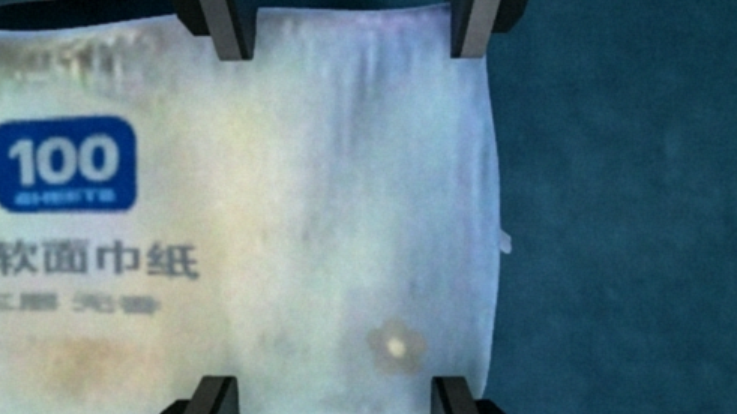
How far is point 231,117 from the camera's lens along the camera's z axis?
0.441 feet

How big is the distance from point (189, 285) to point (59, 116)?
0.170 ft

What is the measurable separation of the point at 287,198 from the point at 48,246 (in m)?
0.061

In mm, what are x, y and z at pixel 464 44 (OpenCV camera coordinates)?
(20, -34, 121)

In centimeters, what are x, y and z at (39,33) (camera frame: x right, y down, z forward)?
(-8.0, -4.2, 13.9)

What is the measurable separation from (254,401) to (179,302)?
29 millimetres

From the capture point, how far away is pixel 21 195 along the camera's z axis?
0.457ft

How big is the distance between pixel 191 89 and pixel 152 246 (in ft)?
0.126

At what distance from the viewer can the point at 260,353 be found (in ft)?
0.431

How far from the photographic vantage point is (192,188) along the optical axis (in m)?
0.136

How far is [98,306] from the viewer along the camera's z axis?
0.451ft

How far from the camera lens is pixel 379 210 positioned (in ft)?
0.423

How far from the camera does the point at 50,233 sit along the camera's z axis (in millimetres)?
139

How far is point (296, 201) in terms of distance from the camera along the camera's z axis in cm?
13.2

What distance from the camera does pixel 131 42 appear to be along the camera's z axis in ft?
0.441

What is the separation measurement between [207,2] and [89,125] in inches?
1.97

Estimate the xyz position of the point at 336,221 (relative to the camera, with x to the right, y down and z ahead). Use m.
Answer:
(-0.007, 0.003, 0.130)

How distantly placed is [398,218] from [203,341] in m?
0.053
